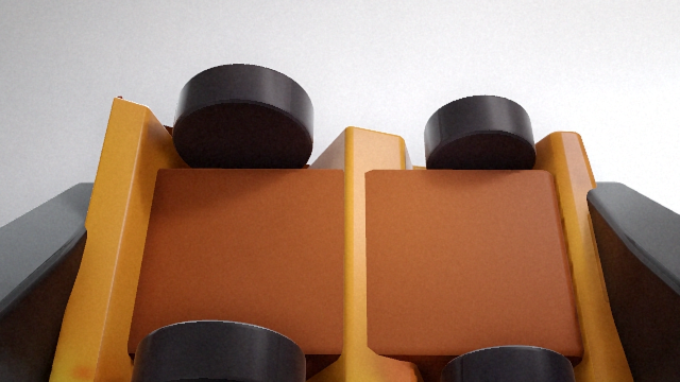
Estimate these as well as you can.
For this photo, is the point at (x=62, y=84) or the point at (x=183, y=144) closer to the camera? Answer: The point at (x=183, y=144)
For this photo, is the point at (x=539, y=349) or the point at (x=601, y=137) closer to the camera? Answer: The point at (x=539, y=349)
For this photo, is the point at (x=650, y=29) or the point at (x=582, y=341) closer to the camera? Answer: The point at (x=582, y=341)
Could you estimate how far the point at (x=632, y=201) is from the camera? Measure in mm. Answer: About 66 millimetres
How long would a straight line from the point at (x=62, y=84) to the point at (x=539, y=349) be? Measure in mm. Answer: About 81 millimetres
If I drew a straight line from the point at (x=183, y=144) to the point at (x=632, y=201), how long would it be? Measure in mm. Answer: About 39 millimetres
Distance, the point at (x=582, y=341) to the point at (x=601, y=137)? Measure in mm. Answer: About 50 millimetres
